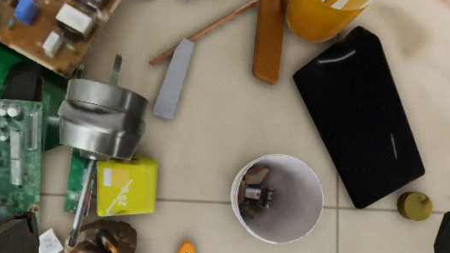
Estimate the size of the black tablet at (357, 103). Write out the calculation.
Actual span: about 16.4 cm
Edges: (330, 46), (398, 189)
Apparent span = sqrt((398 - 330)^2 + (189 - 46)^2) = 158 px
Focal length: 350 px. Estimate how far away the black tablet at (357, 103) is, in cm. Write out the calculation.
Depth = focal length * actual span / apparent span = 350 * 16.4 / 158 = 36.3 cm
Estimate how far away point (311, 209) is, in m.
0.33
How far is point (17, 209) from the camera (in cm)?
35.1
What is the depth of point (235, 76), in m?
0.38
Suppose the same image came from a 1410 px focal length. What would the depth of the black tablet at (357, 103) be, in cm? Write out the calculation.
Depth = focal length * actual span / apparent span = 1410 * 16.4 / 158 = 146.4 cm
